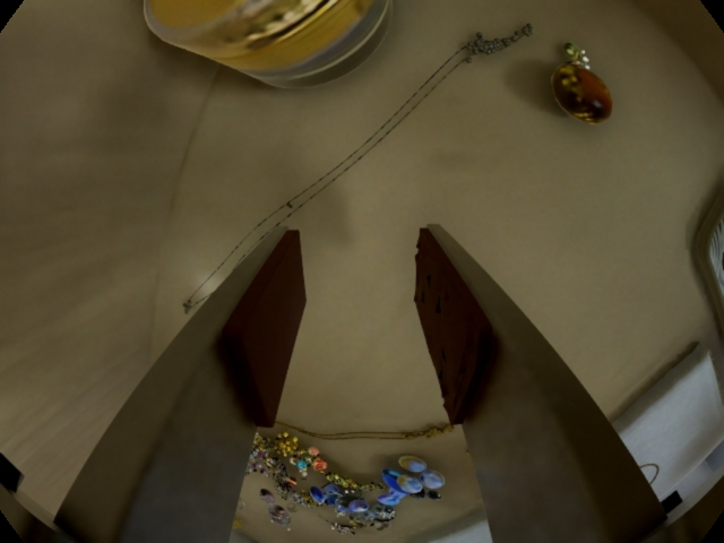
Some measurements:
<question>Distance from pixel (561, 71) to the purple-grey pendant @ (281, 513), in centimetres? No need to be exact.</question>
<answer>26 centimetres</answer>
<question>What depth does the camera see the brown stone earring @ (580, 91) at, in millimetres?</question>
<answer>62 millimetres</answer>
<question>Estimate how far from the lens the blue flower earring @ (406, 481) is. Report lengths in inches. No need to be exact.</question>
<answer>5 inches</answer>
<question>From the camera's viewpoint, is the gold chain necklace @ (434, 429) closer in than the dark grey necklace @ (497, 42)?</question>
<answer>no</answer>
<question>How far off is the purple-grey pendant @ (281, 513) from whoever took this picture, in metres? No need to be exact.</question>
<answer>0.14 metres</answer>
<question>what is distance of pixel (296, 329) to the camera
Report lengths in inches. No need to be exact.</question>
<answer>3 inches</answer>
